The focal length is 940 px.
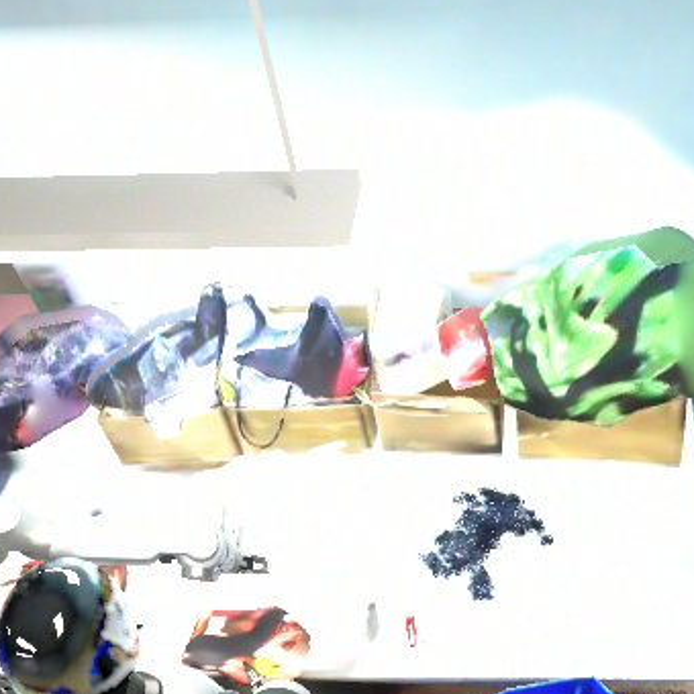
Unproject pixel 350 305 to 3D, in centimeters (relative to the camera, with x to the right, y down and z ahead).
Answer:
(1.0, -10.5, 242.2)

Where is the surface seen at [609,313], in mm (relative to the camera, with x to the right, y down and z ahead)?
(569, -75, 2015)

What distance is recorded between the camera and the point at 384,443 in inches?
90.08

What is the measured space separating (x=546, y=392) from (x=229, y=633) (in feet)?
2.783

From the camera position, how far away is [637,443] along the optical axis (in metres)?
2.109

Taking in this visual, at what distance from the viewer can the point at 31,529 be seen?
1633 millimetres

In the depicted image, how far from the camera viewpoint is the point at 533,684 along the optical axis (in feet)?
5.800

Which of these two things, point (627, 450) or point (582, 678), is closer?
point (582, 678)

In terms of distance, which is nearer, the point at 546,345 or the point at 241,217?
the point at 241,217

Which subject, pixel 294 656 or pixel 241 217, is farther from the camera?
pixel 294 656

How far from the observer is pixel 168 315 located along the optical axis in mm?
2470

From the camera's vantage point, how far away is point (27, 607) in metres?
1.112

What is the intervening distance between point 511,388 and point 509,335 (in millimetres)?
123

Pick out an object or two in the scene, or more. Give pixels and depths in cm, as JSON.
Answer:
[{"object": "dark pouch", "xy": [331, 356], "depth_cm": 224.2}, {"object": "green patterned bag", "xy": [568, 329], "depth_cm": 202.7}, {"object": "cardboard box", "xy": [199, 433], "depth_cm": 231.3}, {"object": "printed bag", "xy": [227, 637], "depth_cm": 199.6}]

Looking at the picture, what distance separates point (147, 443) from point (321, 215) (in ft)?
3.859

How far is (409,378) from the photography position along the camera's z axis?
2169 mm

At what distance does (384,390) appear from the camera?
2172 millimetres

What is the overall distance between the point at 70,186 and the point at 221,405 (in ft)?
3.025
